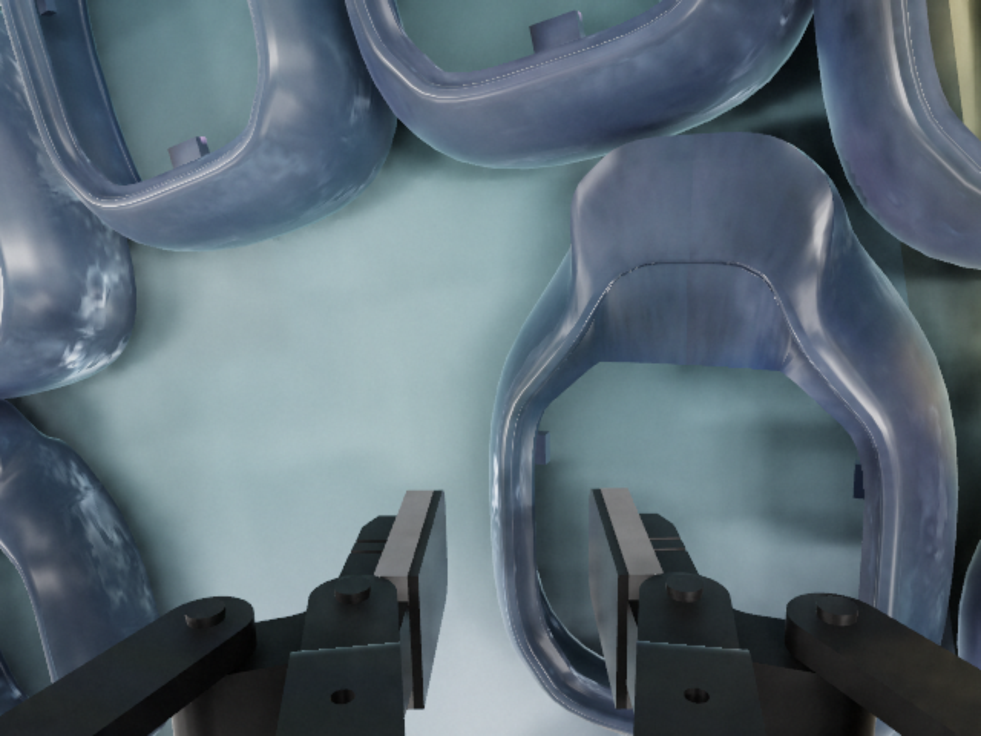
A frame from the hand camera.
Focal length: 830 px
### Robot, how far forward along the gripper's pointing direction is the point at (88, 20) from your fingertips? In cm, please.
About 8.7 centimeters.

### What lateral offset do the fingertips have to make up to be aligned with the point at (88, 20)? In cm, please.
Left: 11.1 centimeters.

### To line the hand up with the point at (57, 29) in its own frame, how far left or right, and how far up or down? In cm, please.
Left: 11.5 centimeters, up: 10.2 centimeters.

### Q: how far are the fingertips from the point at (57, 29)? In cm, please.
About 17.3 centimeters.

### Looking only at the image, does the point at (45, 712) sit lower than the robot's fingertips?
Yes.

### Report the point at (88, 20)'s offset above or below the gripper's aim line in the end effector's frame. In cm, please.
Up: 10.6 centimeters.

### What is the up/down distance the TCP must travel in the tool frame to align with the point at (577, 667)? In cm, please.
Down: 4.3 centimeters.

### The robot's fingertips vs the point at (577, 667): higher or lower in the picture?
Higher.

